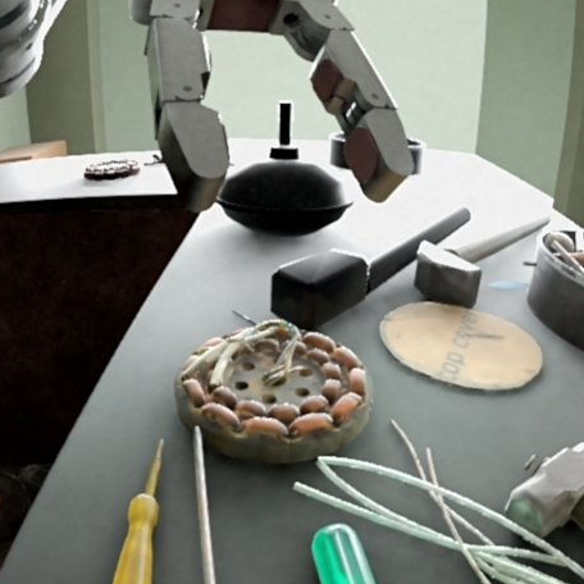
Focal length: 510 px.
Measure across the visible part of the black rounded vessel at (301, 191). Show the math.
Real size ≈ 14.0 cm
Edge pixels: (256, 157), (340, 220)
Apparent size = √((340 − 256)² + (220 − 157)²) = 105 px
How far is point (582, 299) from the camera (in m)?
0.396
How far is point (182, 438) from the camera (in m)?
0.318
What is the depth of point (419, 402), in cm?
35.0
